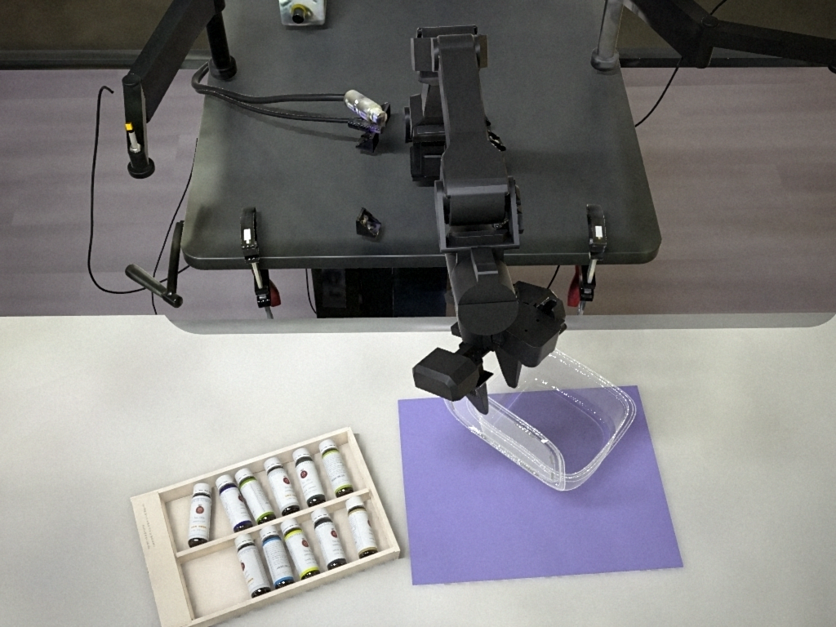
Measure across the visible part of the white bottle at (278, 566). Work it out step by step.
Actual span ≈ 6.5 cm
Edge pixels: (269, 536), (285, 586)
Apparent span = √((285 − 269)² + (586 − 536)²) = 52 px
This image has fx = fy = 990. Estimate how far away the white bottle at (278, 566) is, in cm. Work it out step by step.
Distance = focal length × actual span ÷ apparent span = 990 × 6.5 ÷ 52 = 123.8 cm
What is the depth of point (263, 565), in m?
1.183
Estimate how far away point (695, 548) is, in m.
1.197
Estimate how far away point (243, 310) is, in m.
2.348
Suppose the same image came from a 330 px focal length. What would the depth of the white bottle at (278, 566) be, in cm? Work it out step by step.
Distance = focal length × actual span ÷ apparent span = 330 × 6.5 ÷ 52 = 41.2 cm
